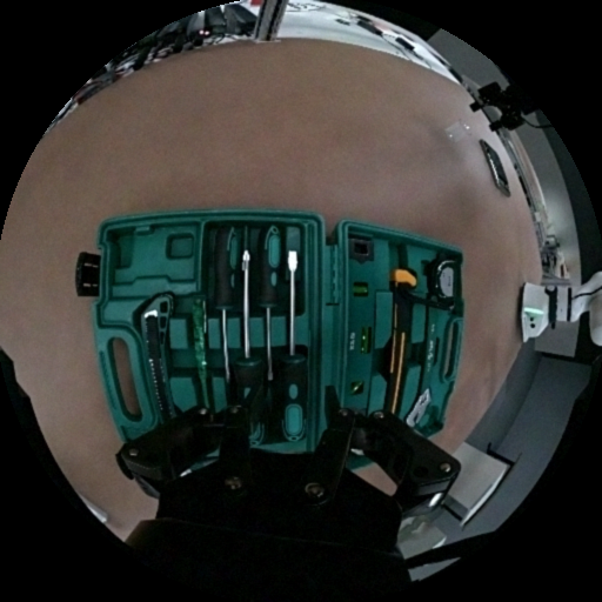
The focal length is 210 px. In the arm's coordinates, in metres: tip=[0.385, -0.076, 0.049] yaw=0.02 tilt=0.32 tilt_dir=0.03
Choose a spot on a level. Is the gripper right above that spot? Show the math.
Level: pixel (359, 359)
Going straight down, the gripper lands at: (281, 373)
Offset right in the picture ~ 0.090 m
Offset up in the picture ~ 0.002 m
Picture right, in the arm's axes = (cos(yaw), sin(yaw)) = (cos(0.02), sin(0.02)) = (1.000, 0.020)
Picture up, in the arm's axes = (-sin(yaw), cos(yaw)) = (-0.020, 1.000)
Move = offset right * picture right + offset up * picture up = 0.090 * (1.000, 0.020) + 0.002 * (-0.020, 1.000) = (0.090, 0.004) m
Goal = tip + move = (0.385, -0.076) + (0.090, 0.004) = (0.475, -0.072) m
Distance to move = sqrt(0.090**2 + 0.004**2) = 0.090 m
Lined up (within 0.02 m)? 0.090 >= 0.02, so no
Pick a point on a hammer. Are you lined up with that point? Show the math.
Hammer: pixel (400, 333)
Going straight down, the gripper lands at: (281, 373)
Offset right in the picture ~ 0.154 m
Offset up in the picture ~ 0.026 m
Picture right, in the arm's axes = (cos(yaw), sin(yaw)) = (cos(0.02), sin(0.02)) = (1.000, 0.020)
Picture up, in the arm's axes = (-sin(yaw), cos(yaw)) = (-0.020, 1.000)
Move = offset right * picture right + offset up * picture up = 0.154 * (1.000, 0.020) + 0.026 * (-0.020, 1.000) = (0.153, 0.029) m
Goal = tip + move = (0.385, -0.076) + (0.153, 0.029) = (0.538, -0.047) m
Distance to move = sqrt(0.153**2 + 0.029**2) = 0.156 m
Lined up (within 0.02 m)? 0.156 >= 0.02, so no
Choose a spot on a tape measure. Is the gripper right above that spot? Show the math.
Tape measure: pixel (434, 272)
Going straight down, the gripper lands at: (281, 373)
Offset right in the picture ~ 0.221 m
Offset up in the picture ~ 0.108 m
Picture right, in the arm's axes = (cos(yaw), sin(yaw)) = (cos(0.02), sin(0.02)) = (1.000, 0.020)
Picture up, in the arm's axes = (-sin(yaw), cos(yaw)) = (-0.020, 1.000)
Move = offset right * picture right + offset up * picture up = 0.221 * (1.000, 0.020) + 0.108 * (-0.020, 1.000) = (0.219, 0.112) m
Goal = tip + move = (0.385, -0.076) + (0.219, 0.112) = (0.604, 0.036) m
Distance to move = sqrt(0.219**2 + 0.112**2) = 0.246 m
Lined up (within 0.02 m)? 0.246 >= 0.02, so no
